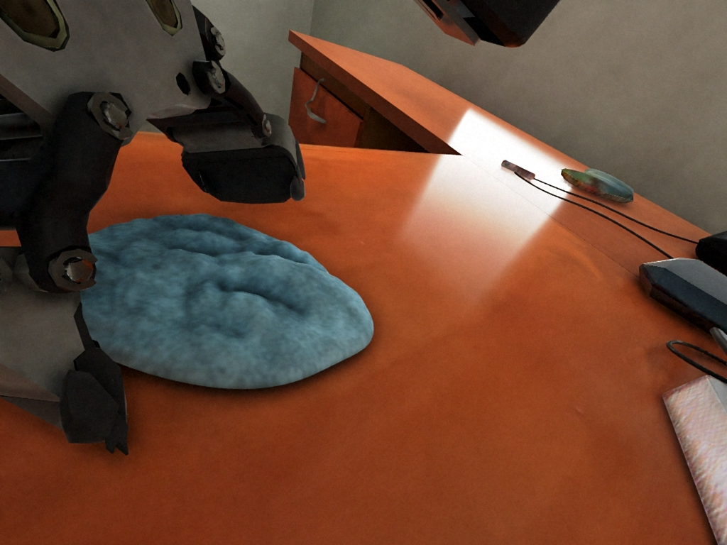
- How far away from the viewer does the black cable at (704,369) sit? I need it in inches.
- ~6.8 in.
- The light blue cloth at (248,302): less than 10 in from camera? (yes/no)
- Yes.
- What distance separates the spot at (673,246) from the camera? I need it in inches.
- ~17.7 in.
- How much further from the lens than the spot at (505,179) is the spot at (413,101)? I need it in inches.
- ~9.3 in.
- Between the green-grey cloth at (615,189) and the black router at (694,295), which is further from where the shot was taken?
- The green-grey cloth.
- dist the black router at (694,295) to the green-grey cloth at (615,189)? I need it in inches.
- ~14.2 in.
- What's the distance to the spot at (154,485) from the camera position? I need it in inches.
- ~3.3 in.
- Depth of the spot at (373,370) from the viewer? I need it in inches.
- ~5.3 in.
